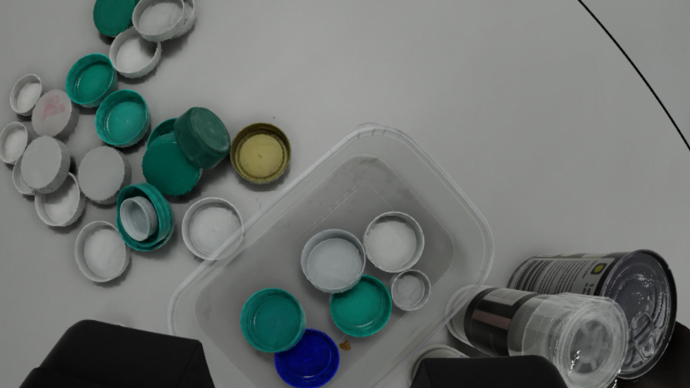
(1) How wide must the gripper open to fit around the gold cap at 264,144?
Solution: Roughly 4.0 cm.
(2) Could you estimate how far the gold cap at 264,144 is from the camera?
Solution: Roughly 27.2 cm.
